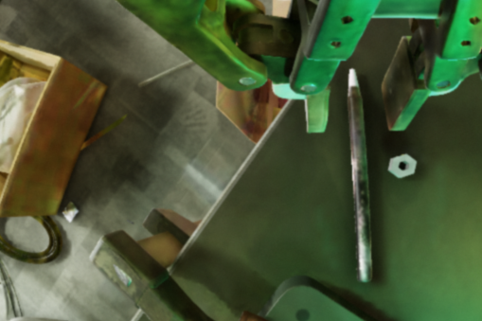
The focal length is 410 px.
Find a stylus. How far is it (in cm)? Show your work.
Position in the image: (356, 131)
Edge pixels: (353, 69), (365, 282)
Size in pixels = √((365 - 353)² + (282 - 69)²) = 213 px
Physical size ≈ 9.4 cm
Distance from the camera = focal length · physical size / size in pixels = 410 · 9.4 / 213 = 18.1 cm
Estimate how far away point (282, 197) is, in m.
0.182
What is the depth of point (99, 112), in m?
0.977
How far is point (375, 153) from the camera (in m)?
0.183
